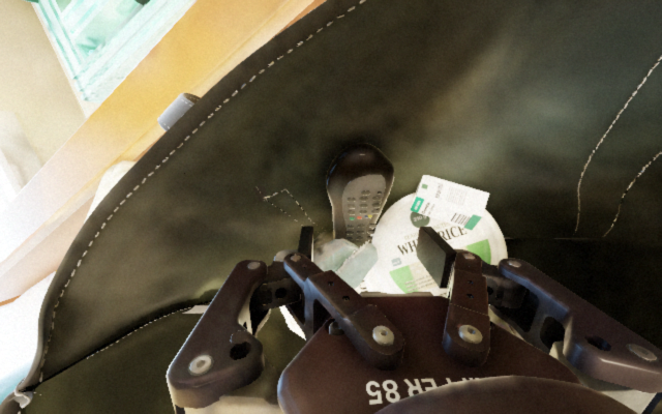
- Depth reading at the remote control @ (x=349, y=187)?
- Roughly 23.0 cm
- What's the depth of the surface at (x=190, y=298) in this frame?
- Roughly 23.1 cm
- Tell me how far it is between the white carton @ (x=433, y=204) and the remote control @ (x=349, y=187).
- Roughly 9.6 cm
